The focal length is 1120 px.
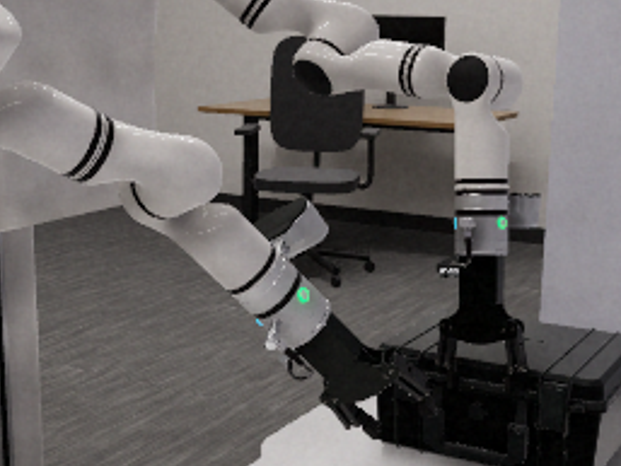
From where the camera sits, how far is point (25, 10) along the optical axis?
3.496 ft

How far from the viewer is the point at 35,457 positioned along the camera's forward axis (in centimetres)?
139.9

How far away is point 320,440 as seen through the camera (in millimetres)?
1353

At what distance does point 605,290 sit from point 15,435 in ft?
2.637

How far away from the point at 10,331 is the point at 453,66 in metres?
0.608

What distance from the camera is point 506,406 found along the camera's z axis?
49.02 inches

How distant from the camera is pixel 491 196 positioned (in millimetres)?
1209

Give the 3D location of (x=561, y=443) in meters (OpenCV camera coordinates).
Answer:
(0.274, 0.229, 1.222)

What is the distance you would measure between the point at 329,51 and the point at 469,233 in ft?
0.940

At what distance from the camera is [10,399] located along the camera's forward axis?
1347mm

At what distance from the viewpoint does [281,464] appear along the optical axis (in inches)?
50.31

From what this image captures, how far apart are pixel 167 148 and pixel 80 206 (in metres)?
0.302

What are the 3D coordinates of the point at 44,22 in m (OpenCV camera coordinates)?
(-0.259, -0.205, 1.090)

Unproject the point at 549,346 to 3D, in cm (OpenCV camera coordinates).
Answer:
(28.0, 13.3, 131.8)

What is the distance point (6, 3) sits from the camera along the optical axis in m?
1.043

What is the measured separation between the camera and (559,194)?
5.079 feet
